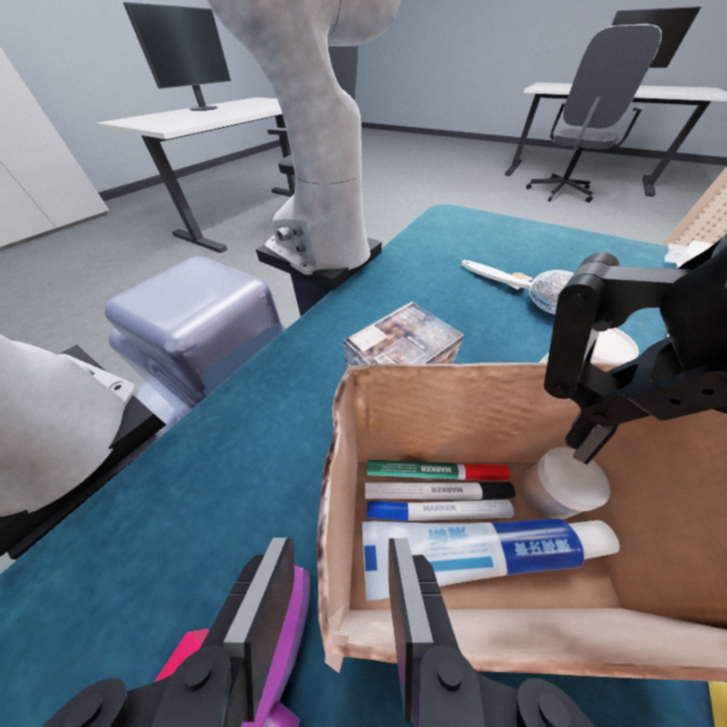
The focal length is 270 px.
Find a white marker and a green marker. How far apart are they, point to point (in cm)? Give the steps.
White marker: at (468, 508), depth ≈ 25.1 cm
Green marker: at (447, 473), depth ≈ 27.3 cm
Difference across the image ≈ 2.7 cm
Depth difference = 27.3 - 25.1 = 2.2 cm
Total distance = sqrt(difference across the image^2 + depth difference^2) = sqrt(2.7^2 + 2.2^2) = 3.5 cm
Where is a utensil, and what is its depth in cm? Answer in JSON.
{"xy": [545, 299], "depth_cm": 42.8}
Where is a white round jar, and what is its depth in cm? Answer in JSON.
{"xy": [540, 501], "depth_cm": 25.1}
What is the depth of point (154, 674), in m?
0.20
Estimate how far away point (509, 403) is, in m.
0.21
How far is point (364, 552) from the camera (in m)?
0.24
